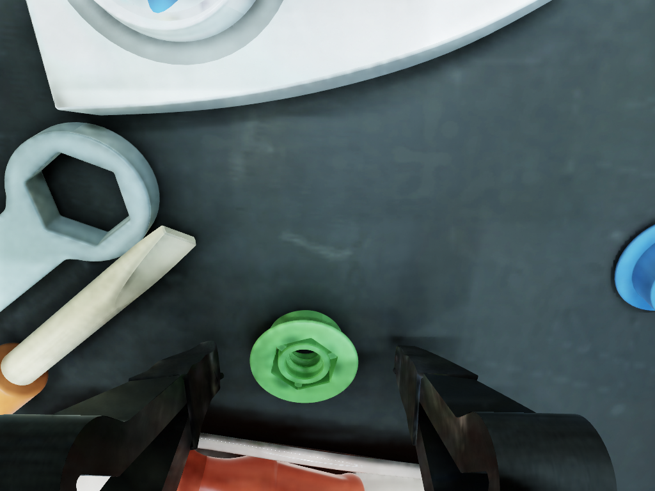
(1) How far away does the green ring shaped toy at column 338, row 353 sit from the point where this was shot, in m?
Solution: Approx. 0.154 metres.
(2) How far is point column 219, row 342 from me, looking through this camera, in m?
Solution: Approx. 0.170 metres.
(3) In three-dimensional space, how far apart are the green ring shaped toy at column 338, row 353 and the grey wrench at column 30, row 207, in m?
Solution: Approx. 0.096 metres.
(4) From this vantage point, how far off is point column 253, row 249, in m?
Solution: Approx. 0.152 metres.
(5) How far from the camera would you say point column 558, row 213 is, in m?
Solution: Approx. 0.146 metres.
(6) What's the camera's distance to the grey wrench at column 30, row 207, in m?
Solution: Approx. 0.132 metres.
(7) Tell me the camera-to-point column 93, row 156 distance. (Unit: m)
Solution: Approx. 0.126 metres.
